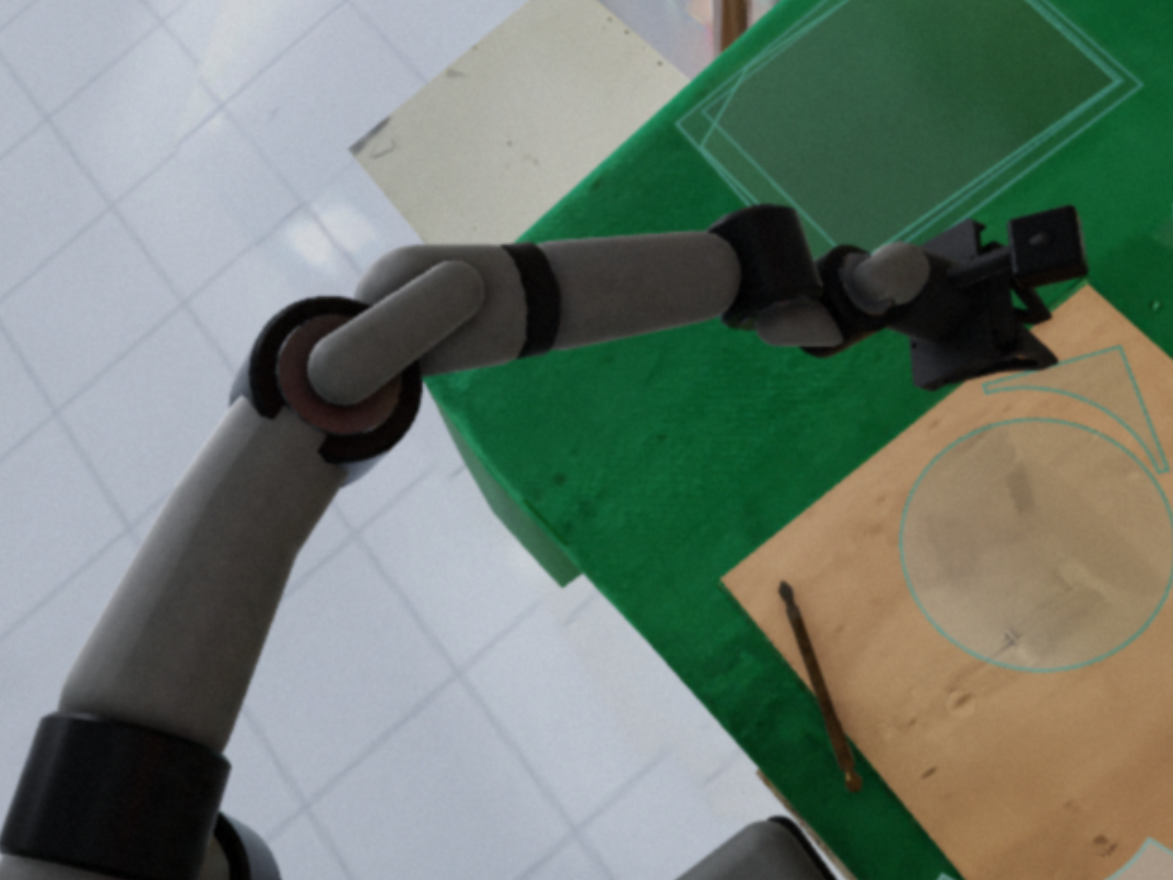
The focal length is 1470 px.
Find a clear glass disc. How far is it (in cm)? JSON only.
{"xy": [1040, 495], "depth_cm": 102.3}
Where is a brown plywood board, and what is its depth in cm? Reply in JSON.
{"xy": [1059, 806], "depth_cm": 94.3}
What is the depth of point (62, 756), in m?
0.629
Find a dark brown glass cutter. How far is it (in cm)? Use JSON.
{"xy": [855, 784], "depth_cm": 97.6}
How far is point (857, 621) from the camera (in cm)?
102.9
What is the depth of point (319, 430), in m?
0.716
